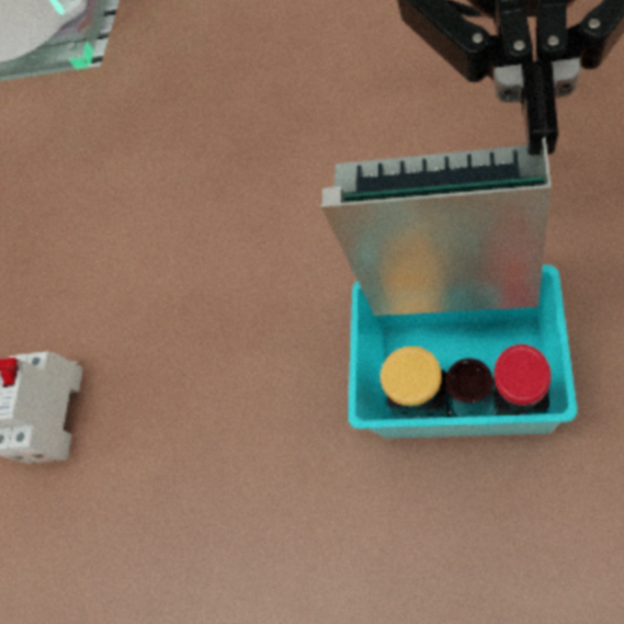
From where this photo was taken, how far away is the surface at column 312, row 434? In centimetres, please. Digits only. 50.1
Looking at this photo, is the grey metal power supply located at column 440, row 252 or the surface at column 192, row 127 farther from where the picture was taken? surface at column 192, row 127
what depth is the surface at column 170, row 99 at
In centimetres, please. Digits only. 70.3
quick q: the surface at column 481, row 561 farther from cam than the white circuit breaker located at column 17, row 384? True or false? False.
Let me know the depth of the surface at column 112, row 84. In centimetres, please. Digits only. 73.8
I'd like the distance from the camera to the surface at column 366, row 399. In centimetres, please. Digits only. 44.5
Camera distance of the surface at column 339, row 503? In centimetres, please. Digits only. 47.3
